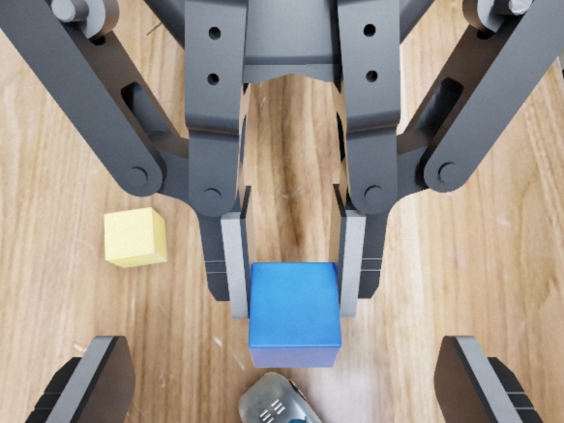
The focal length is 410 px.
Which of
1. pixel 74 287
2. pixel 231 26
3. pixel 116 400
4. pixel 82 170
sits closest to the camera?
pixel 231 26

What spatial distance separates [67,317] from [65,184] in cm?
8.1

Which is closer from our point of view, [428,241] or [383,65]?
[383,65]

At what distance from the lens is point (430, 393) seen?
0.220 meters

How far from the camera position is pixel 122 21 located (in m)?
0.293

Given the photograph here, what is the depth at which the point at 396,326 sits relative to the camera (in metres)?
0.230

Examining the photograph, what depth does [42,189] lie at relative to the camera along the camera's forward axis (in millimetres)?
257

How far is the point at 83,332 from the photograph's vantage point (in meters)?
0.231

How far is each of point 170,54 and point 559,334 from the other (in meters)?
0.297

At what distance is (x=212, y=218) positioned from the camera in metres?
0.114

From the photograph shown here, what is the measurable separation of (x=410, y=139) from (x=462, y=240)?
0.513ft

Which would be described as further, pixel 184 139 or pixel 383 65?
pixel 184 139

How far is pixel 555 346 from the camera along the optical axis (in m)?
0.226

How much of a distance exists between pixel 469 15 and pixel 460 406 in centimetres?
9.3

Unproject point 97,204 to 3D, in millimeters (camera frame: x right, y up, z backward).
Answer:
(-113, 4, -253)

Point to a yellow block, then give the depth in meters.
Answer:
(125, 250), 0.218 meters

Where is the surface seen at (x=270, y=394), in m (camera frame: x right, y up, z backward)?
(-0.006, -0.093, -0.210)

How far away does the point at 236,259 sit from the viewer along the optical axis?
116 millimetres

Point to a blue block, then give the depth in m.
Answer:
(303, 323), 0.113 m
